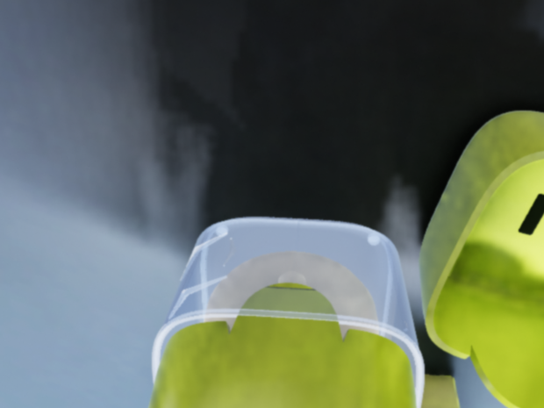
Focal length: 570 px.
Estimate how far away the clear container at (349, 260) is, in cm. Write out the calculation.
True size ~ 4.1 cm
Edge pixels: (176, 291), (413, 327)
Apparent size = sqrt((413 - 176)**2 + (327 - 291)**2) = 240 px
Depth = focal length * true size / apparent size = 570 * 4.1 / 240 = 9.7 cm
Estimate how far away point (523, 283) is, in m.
0.121
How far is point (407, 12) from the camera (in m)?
0.100
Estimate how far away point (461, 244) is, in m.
0.094
